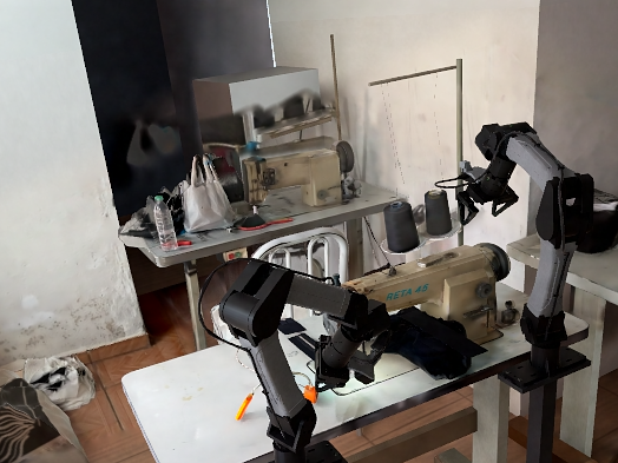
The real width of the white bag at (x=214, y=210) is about 0.17 m.
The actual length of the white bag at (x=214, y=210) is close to 0.31 m.
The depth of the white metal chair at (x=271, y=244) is 2.17 m.
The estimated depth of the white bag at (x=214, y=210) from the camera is 2.69 m.
